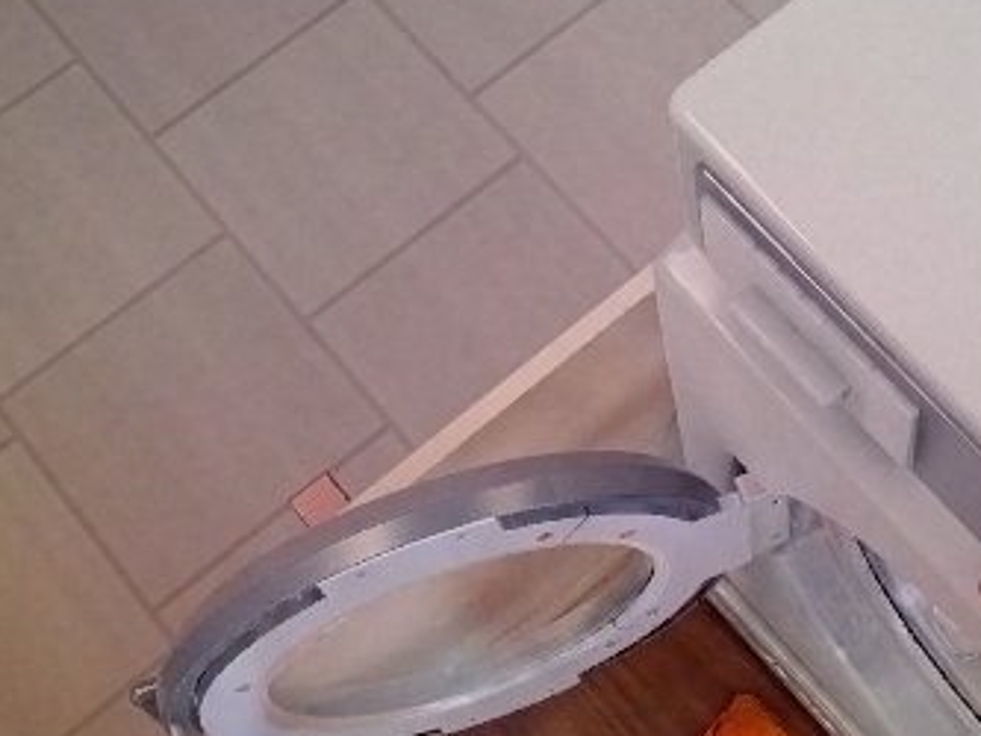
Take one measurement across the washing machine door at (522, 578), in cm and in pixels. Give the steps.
Real size ≈ 25.8 cm
Opposite edges: (136, 707), (741, 506)
Apparent size = √((741 - 136)² + (707 - 506)²) = 638 px
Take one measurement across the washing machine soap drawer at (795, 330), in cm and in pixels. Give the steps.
Real size ≈ 10.0 cm
Opposite edges: (704, 237), (913, 452)
Apparent size = √((913 - 704)² + (452 - 237)²) = 300 px
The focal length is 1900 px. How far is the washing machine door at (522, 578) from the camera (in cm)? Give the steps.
Depth = focal length × real size / apparent size = 1900 × 25.8 / 638 = 76.8 cm
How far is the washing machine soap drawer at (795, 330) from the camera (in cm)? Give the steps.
Depth = focal length × real size / apparent size = 1900 × 10.0 / 300 = 63.3 cm
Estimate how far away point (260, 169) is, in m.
2.134
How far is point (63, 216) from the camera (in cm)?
212.3
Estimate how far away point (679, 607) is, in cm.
86.0
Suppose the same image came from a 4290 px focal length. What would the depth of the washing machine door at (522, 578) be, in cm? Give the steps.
Depth = focal length × real size / apparent size = 4290 × 25.8 / 638 = 173.5 cm
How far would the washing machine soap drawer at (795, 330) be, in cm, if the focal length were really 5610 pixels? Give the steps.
Depth = focal length × real size / apparent size = 5610 × 10.0 / 300 = 187.0 cm
